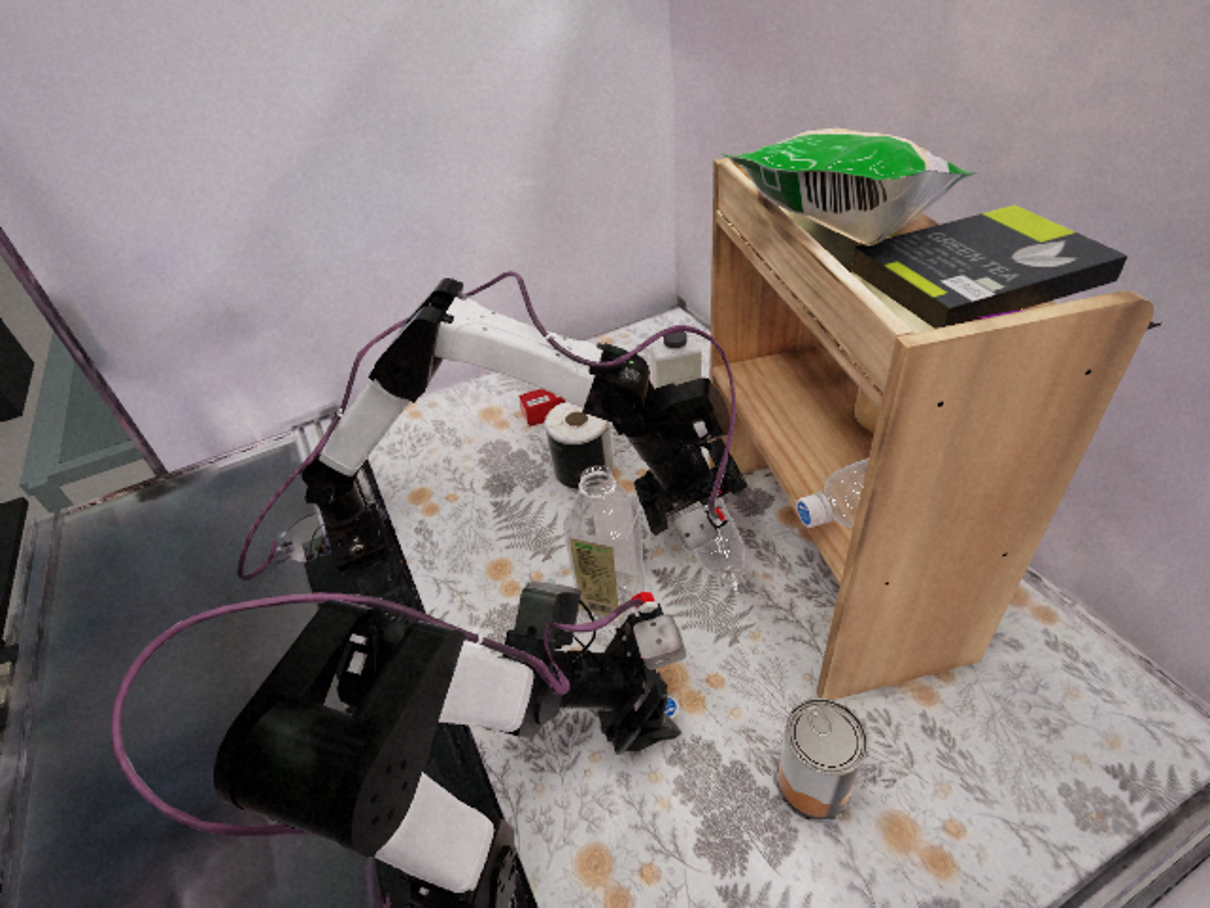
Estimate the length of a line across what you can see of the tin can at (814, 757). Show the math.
Physical span ≈ 7.0 cm
Edges: (783, 750), (859, 769)
Span in pixels = √((859 − 783)² + (769 − 750)²) = 78 px
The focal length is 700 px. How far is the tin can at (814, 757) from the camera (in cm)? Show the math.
Depth = focal length × physical span / span in pixels = 700 × 7.0 / 78 = 62.8 cm
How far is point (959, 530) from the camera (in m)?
0.633
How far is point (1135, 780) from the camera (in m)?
0.708
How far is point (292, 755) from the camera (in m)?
0.366
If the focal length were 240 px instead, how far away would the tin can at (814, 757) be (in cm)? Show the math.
Depth = focal length × physical span / span in pixels = 240 × 7.0 / 78 = 21.5 cm
